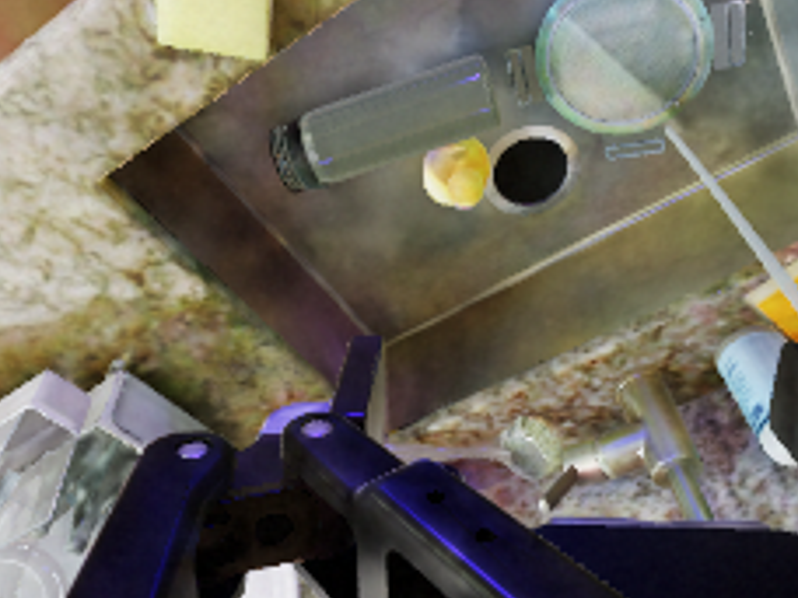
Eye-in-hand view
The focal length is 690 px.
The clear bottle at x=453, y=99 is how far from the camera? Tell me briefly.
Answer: Seen from the camera, the clear bottle at x=453, y=99 lies at a depth of 59.5 cm.
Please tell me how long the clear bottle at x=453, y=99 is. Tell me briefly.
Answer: Judging from the image, the clear bottle at x=453, y=99 is about 20.5 cm long.
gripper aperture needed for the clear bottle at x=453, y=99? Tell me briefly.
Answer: The true width of the clear bottle at x=453, y=99 is 6.3 cm.
